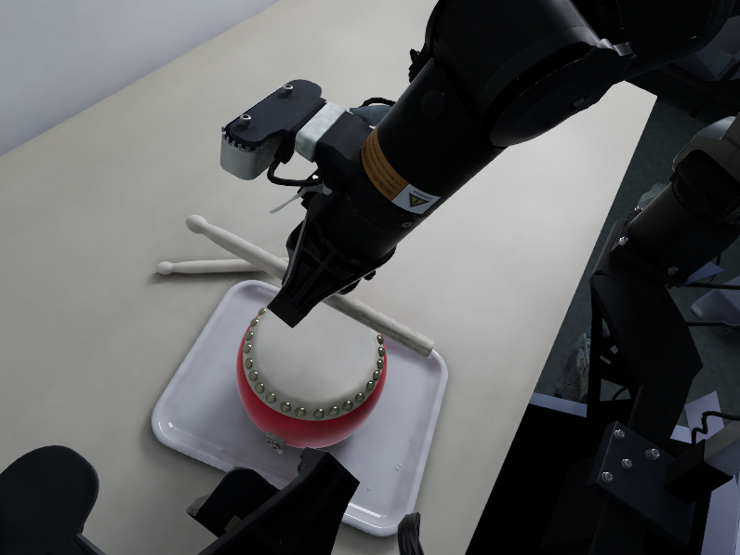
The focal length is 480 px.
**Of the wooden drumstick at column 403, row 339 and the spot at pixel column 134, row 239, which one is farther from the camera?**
The spot at pixel column 134, row 239

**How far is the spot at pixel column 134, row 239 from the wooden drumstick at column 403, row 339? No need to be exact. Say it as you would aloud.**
Thirty-eight centimetres

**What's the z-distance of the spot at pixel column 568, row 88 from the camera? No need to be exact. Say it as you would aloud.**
Nineteen centimetres

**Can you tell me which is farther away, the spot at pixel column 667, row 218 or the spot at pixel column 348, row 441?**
The spot at pixel column 667, row 218

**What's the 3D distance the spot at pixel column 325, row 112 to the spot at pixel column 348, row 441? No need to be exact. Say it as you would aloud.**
Thirty-two centimetres

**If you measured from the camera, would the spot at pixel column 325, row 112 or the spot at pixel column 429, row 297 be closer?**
The spot at pixel column 325, row 112

